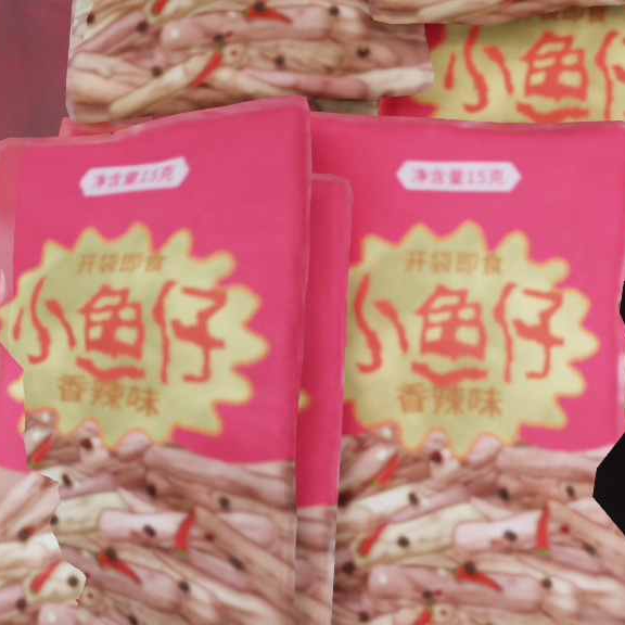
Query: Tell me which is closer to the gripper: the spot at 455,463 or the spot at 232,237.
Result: the spot at 232,237
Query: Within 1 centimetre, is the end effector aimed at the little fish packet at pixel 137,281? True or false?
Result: false
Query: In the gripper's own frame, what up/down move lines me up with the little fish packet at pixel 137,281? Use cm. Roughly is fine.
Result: down by 2 centimetres
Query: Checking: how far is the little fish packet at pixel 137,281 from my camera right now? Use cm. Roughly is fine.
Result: 20 centimetres
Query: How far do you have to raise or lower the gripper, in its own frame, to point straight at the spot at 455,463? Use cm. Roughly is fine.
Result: down by 5 centimetres
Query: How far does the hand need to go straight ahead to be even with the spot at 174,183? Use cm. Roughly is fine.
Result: 10 centimetres
